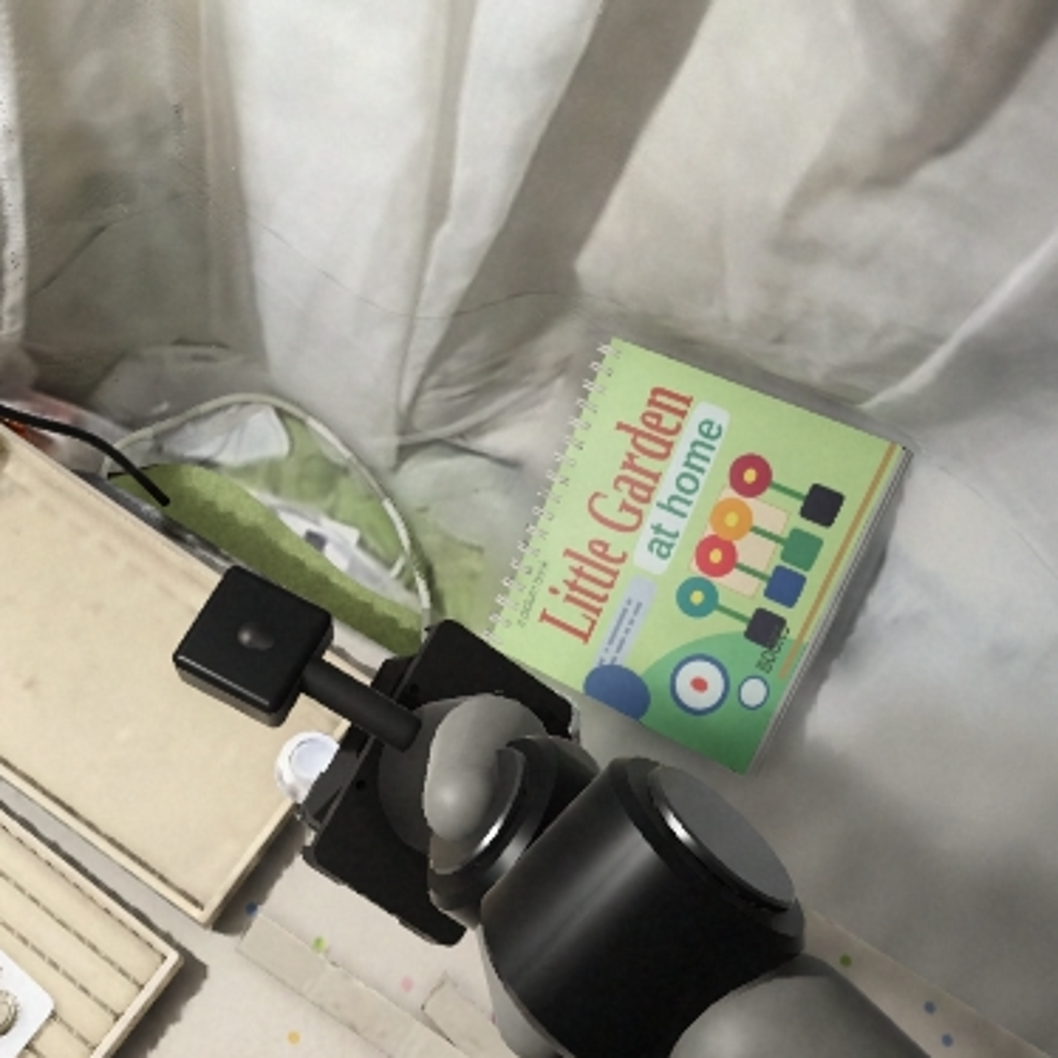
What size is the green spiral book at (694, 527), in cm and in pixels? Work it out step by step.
True size ≈ 17.8 cm
Edge pixels: (608, 704), (760, 393)
Size in the image = √((760 - 608)² + (704 - 393)²) = 346 px
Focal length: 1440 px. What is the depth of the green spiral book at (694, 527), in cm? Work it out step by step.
Distance = focal length × true size / size in the image = 1440 × 17.8 / 346 = 74.1 cm
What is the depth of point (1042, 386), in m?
0.598
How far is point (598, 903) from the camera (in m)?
0.336
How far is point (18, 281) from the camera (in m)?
0.688
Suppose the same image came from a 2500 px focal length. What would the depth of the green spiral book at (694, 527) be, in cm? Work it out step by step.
Distance = focal length × true size / size in the image = 2500 × 17.8 / 346 = 128.6 cm
